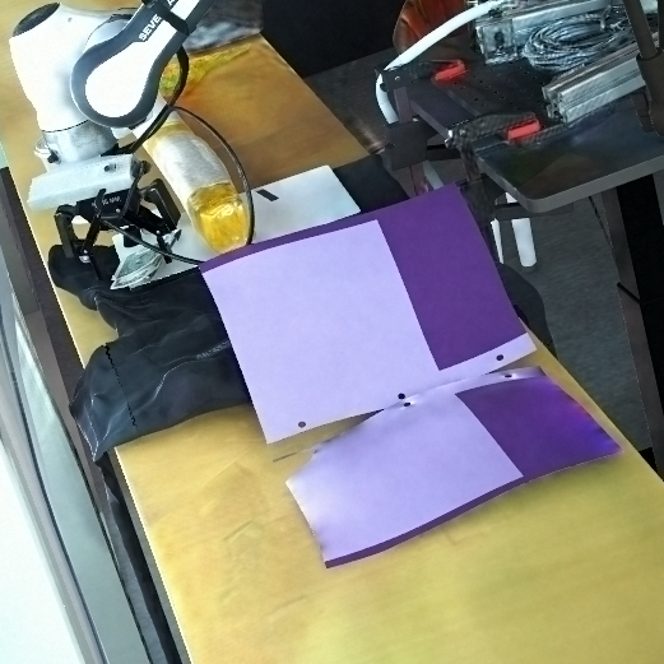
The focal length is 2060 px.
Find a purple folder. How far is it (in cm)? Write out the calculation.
Position in the image: (326, 335)
Opposite edges: (259, 420), (515, 314)
Apparent size = √((515 - 259)² + (420 - 314)²) = 277 px
Physical size ≈ 28.7 cm
Distance = focal length × physical size / apparent size = 2060 × 28.7 / 277 = 213.4 cm
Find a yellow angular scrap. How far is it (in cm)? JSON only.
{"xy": [204, 64], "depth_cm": 326.3}
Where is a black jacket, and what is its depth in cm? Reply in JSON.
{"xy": [182, 340], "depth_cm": 233.1}
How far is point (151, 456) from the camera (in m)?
2.17
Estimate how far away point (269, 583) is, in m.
1.88
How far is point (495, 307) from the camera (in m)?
2.13
